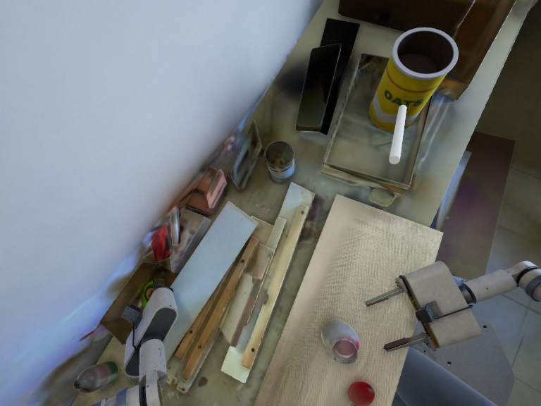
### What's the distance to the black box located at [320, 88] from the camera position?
789 mm.

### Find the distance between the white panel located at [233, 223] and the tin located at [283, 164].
196 mm.

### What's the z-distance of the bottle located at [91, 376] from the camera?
616 mm.

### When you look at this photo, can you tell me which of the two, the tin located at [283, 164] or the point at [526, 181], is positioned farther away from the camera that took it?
The point at [526, 181].

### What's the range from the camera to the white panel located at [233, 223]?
681 mm.

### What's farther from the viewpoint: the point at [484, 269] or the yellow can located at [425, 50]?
The point at [484, 269].

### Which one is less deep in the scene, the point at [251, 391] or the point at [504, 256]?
The point at [251, 391].

